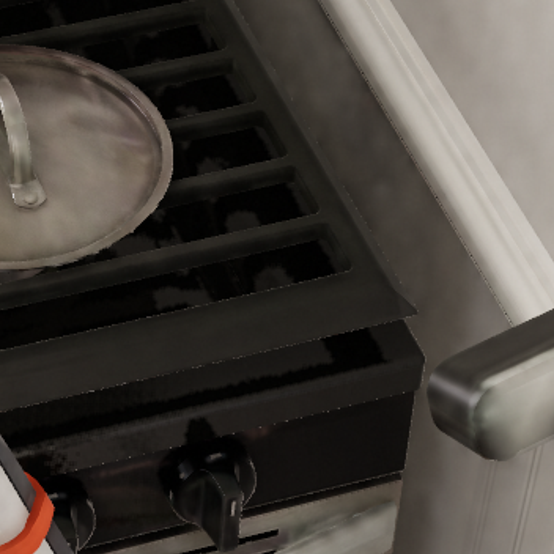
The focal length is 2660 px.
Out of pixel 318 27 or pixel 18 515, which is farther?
pixel 318 27

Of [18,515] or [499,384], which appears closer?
[499,384]

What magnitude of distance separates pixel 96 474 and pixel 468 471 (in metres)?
0.303

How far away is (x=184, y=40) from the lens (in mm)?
1680

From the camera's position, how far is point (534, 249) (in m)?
1.518

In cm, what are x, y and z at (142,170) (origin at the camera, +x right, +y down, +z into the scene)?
(-7.7, -6.1, 152.3)

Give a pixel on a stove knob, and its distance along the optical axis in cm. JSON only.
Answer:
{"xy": [213, 480], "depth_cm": 147.6}

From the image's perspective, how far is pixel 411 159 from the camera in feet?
5.490

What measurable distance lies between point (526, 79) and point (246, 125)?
0.586 feet

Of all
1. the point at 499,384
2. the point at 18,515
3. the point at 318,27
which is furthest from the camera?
the point at 318,27

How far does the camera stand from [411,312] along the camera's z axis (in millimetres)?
1471

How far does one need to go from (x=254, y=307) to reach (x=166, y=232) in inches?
6.06

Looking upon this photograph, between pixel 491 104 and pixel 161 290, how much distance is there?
22.1 cm

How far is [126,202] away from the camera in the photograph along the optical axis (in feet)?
4.932

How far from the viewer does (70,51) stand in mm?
1707

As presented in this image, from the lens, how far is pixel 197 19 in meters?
1.645

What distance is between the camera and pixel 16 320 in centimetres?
152.7

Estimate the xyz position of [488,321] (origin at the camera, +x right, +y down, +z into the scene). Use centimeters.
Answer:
(12.7, 2.7, 160.1)

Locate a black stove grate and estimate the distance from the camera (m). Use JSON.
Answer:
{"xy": [367, 290], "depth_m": 1.469}
